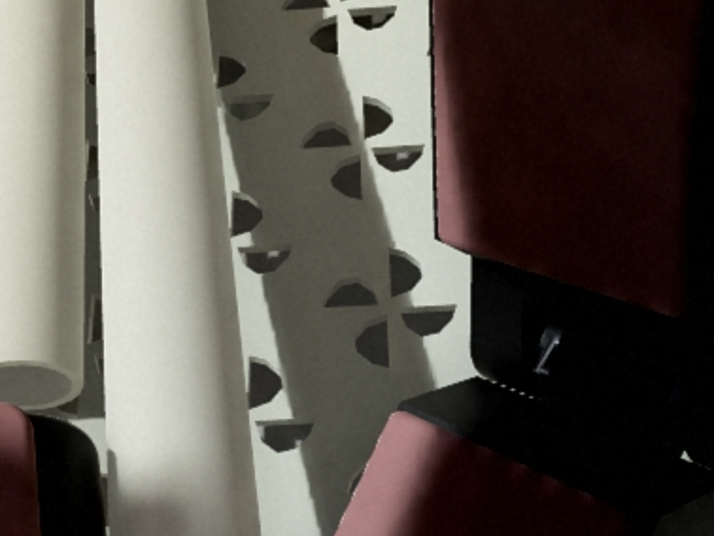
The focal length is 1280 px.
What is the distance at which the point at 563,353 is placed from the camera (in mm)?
108

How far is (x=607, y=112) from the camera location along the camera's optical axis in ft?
0.290

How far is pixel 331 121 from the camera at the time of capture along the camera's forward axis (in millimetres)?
166

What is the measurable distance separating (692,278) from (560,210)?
0.011 m

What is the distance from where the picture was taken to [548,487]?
95 mm

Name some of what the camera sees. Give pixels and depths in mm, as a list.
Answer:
- white tube [157, 410]: 113 mm

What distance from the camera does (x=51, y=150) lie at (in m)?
0.153

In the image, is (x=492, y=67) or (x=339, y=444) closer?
(x=492, y=67)

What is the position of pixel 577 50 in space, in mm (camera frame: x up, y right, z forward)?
(15, 15, 89)

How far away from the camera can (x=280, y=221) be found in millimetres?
159

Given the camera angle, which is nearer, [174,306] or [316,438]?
[174,306]

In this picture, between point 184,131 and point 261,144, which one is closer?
point 184,131

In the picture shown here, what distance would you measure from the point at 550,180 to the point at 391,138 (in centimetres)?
7.2

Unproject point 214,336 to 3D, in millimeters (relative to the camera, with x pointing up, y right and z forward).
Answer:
(-6, -13, 119)

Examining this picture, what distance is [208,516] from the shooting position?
0.352 ft

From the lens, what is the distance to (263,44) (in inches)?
6.82
